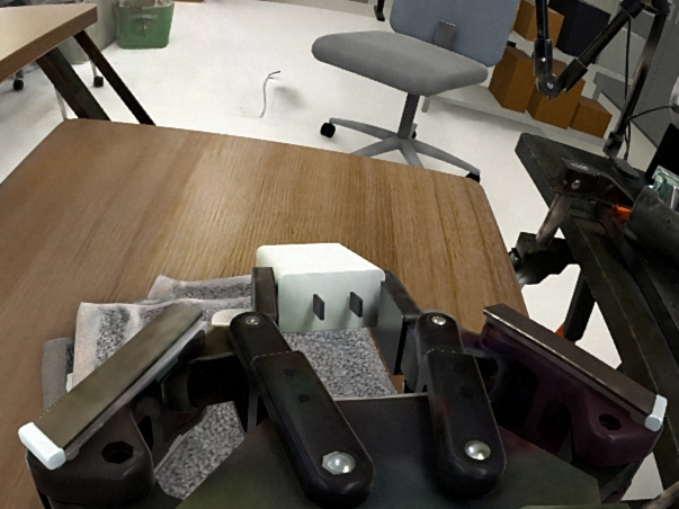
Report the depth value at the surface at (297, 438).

Around 7.8 centimeters.

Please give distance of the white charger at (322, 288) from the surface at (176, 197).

Around 25.7 centimeters.

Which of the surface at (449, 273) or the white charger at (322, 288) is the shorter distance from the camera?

The white charger at (322, 288).

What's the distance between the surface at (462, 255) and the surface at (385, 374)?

Around 17.0 centimeters.

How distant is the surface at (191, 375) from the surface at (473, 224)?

Around 35.9 centimeters.

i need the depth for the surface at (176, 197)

Around 37.3 centimeters.

